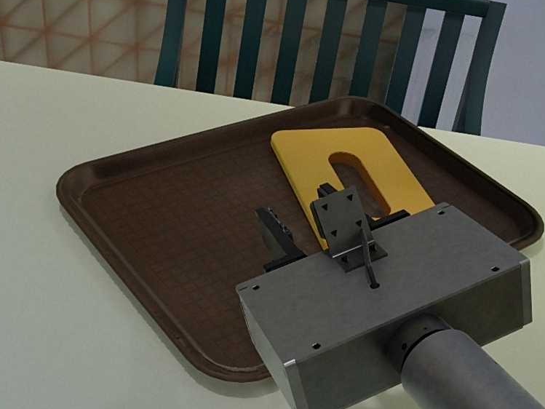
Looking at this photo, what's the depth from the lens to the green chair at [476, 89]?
1.134 m

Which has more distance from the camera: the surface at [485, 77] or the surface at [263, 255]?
The surface at [485, 77]

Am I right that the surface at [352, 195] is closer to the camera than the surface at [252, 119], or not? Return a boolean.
True

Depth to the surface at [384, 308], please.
0.362 m

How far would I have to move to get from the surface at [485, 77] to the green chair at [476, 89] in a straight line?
0.023 m

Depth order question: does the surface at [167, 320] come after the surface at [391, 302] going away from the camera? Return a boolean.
True

